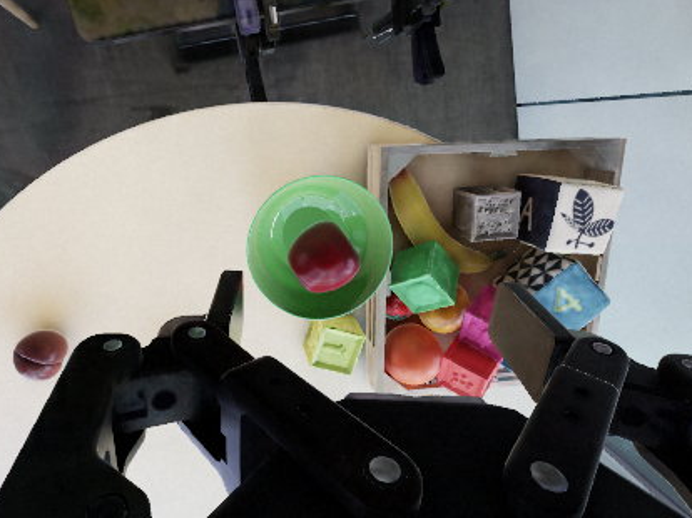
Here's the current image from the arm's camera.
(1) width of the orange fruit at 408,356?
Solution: About 6.7 cm
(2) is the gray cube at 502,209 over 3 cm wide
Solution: Yes
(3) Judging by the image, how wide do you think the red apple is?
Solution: About 6.9 cm
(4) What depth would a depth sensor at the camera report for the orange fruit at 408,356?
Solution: About 54.6 cm
